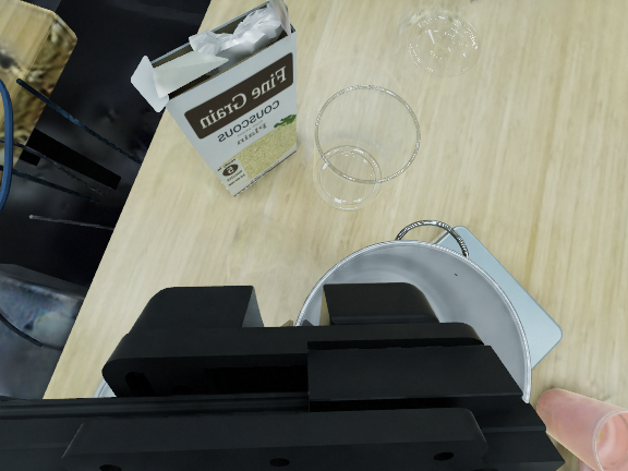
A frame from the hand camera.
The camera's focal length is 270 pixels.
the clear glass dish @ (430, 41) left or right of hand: Right.
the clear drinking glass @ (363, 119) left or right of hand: Right.
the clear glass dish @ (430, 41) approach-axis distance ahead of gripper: 30.5cm.
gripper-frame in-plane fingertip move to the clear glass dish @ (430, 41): Right 16.9cm, up 15.8cm.
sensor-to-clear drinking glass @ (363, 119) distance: 27.3cm.
